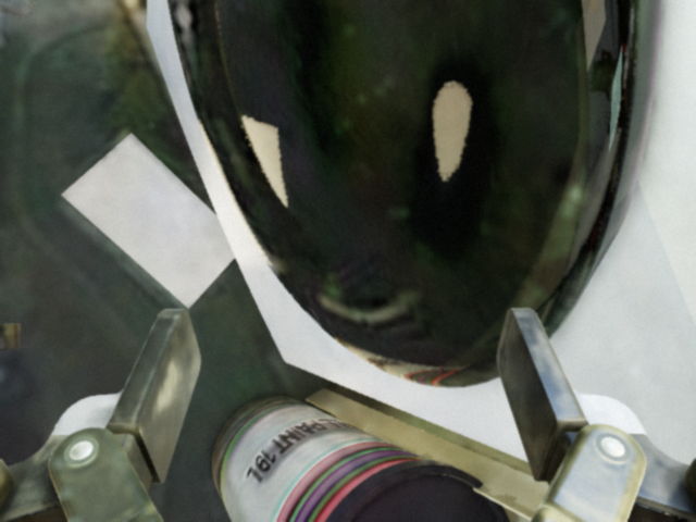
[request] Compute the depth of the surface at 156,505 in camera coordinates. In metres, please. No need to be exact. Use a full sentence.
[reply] Measured from the camera, the surface at 156,505 is 0.88 metres away.
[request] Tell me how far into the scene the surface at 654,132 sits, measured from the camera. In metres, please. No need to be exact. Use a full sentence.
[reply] The range from the camera to the surface at 654,132 is 0.19 metres.
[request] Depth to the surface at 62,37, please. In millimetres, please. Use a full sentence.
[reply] From the lens, the surface at 62,37 is about 886 millimetres away.
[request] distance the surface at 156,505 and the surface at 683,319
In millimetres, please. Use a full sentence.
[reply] The segment joining the surface at 156,505 and the surface at 683,319 has a length of 918 millimetres.
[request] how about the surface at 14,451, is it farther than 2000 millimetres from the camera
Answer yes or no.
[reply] no
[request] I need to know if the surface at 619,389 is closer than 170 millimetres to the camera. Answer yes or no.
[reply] no
